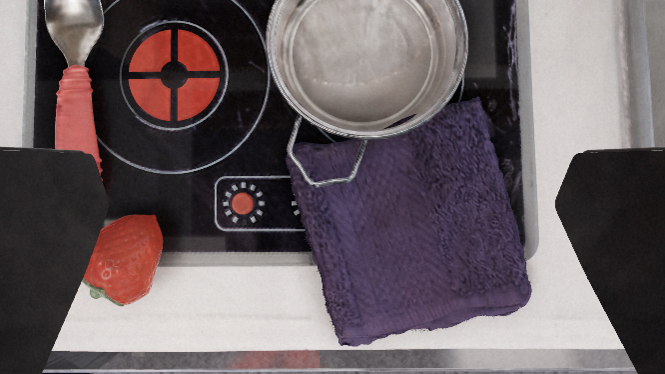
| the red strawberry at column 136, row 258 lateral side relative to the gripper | left |
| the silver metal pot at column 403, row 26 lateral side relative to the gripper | right |
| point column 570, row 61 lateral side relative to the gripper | right |
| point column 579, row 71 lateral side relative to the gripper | right |
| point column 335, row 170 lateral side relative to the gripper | right |
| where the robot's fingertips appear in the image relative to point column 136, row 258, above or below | above |
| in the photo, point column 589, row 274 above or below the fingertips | below |
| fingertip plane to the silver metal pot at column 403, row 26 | 0.213 m |
